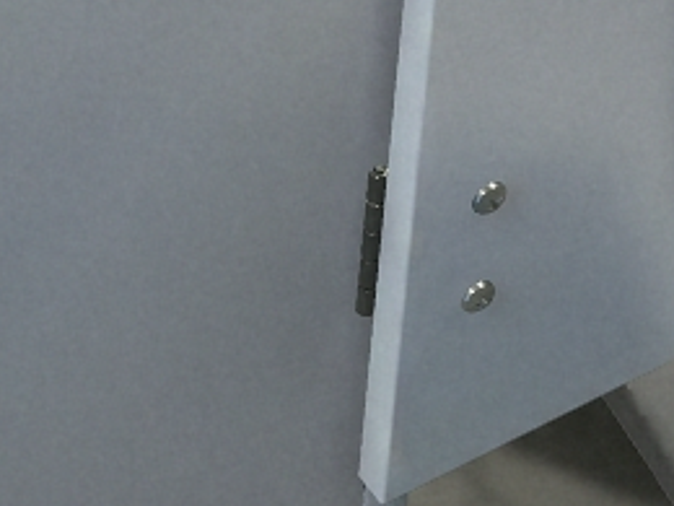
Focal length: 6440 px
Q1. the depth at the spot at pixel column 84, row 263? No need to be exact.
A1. Close to 1.3 m.

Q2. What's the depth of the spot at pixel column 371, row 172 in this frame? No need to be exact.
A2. About 1.3 m from the camera.

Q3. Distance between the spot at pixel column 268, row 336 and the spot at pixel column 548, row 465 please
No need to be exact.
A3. Around 1.1 m, point to point.

